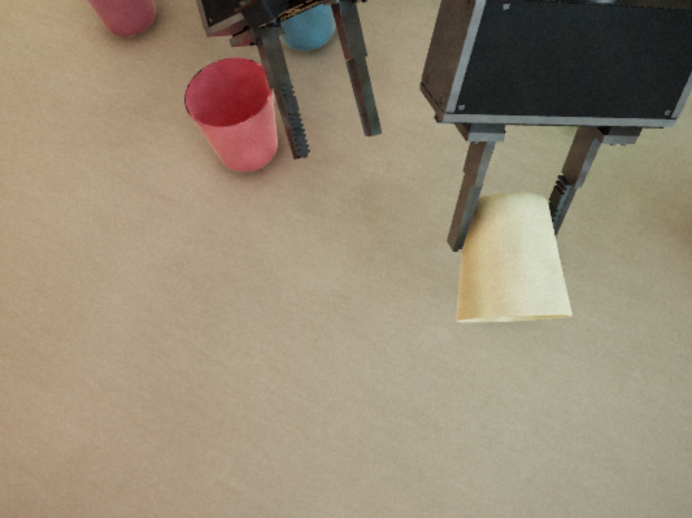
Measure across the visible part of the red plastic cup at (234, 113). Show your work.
Actual span ≈ 10.1 cm
Endpoints: (214, 62), (256, 170)
Span in pixels = √((256 - 214)² + (170 - 62)²) = 116 px
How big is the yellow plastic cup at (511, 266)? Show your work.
Actual span ≈ 8.4 cm
Endpoints: (507, 193), (514, 320)
Span in pixels = √((514 - 507)² + (320 - 193)²) = 127 px
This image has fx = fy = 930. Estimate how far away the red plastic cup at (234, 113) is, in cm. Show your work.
Distance from the camera = focal length · actual span / span in pixels = 930 · 10.1 / 116 = 81.0 cm
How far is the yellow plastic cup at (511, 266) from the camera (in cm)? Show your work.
Distance from the camera = focal length · actual span / span in pixels = 930 · 8.4 / 127 = 61.5 cm
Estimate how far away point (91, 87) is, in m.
0.934
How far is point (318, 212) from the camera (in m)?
0.810
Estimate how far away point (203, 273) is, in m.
0.801
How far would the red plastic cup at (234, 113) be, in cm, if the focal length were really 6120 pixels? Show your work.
Distance from the camera = focal length · actual span / span in pixels = 6120 · 10.1 / 116 = 532.9 cm
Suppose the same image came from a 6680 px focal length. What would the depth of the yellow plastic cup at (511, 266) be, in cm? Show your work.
Distance from the camera = focal length · actual span / span in pixels = 6680 · 8.4 / 127 = 441.8 cm
